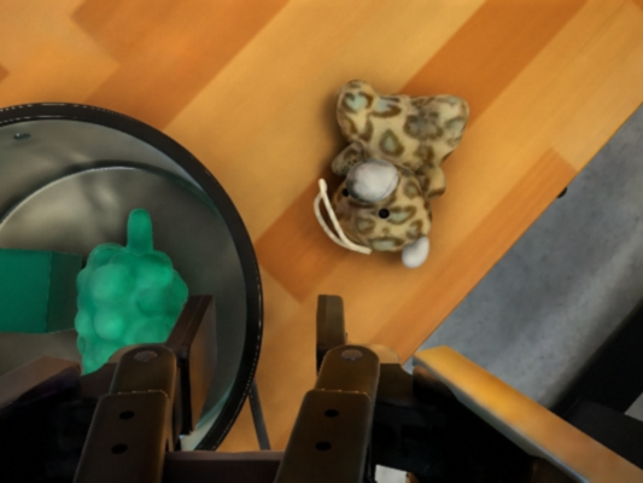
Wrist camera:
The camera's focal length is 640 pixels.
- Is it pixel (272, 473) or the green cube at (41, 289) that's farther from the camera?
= green cube at (41, 289)
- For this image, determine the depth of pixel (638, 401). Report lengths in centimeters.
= 81.8
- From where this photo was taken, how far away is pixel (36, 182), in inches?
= 10.0
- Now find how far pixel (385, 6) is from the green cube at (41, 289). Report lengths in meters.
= 0.173
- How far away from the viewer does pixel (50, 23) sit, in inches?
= 10.4
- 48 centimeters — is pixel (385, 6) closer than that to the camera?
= Yep
